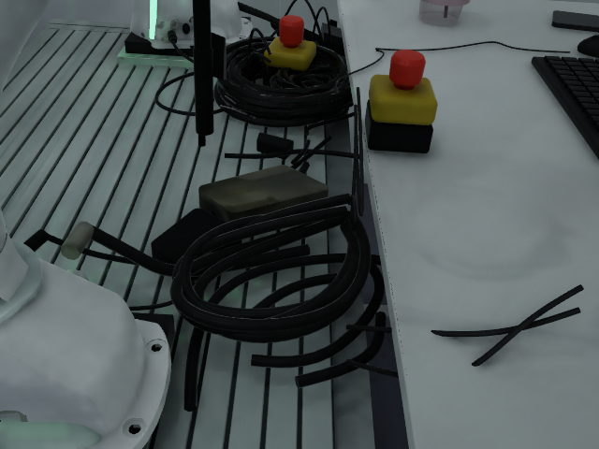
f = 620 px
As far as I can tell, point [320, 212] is 0.676 m from the camera.
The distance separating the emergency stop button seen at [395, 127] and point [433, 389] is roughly 0.352 m.
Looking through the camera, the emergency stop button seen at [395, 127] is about 0.724 m away.
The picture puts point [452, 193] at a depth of 0.681 m.
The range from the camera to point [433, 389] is 0.462 m.
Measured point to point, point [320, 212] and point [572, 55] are 0.631 m apart.
